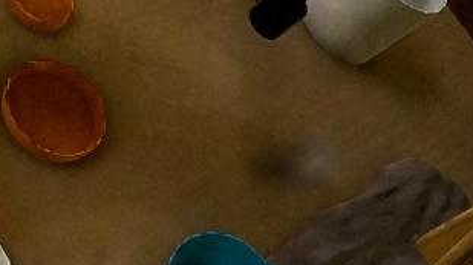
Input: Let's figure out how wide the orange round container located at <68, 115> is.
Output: Roughly 88 millimetres.
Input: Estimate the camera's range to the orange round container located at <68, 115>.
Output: It's roughly 696 millimetres from the lens.
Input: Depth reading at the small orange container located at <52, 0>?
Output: It's roughly 756 millimetres from the lens.
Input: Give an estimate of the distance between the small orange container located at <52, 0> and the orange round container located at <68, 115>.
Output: Roughly 117 millimetres.
